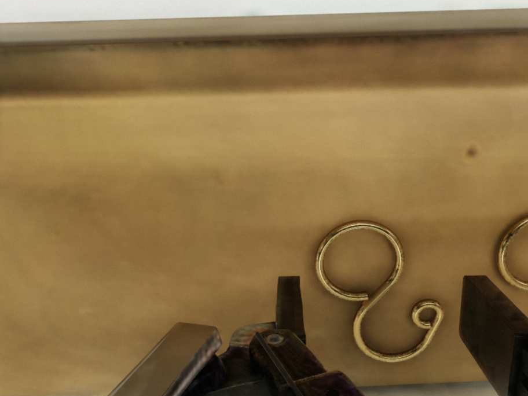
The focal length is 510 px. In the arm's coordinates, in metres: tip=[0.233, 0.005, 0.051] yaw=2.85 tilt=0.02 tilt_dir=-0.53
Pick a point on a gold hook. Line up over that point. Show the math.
Gold hook: pixel (371, 299)
Going straight down, the gripper lands at: (362, 256)
Offset right in the picture ≈ 0.005 m
Offset up in the picture ≈ -0.018 m
Picture right, in the arm's axes = (cos(yaw), sin(yaw)) = (cos(2.85), sin(2.85)) = (-0.958, 0.287)
Picture up, in the arm's axes = (-sin(yaw), cos(yaw)) = (-0.287, -0.958)
Move = offset right * picture right + offset up * picture up = 0.005 * (-0.958, 0.287) + (-0.018) * (-0.287, -0.958) = (0.000, 0.019) m
Target = tip + move = (0.233, 0.005) + (0.000, 0.019) = (0.233, 0.024) m
Length of the move = sqrt(0.000^2 + 0.019^2) = 0.019 m
Lined up before the move (within 0.02 m)? 0.019 < 0.02, so yes
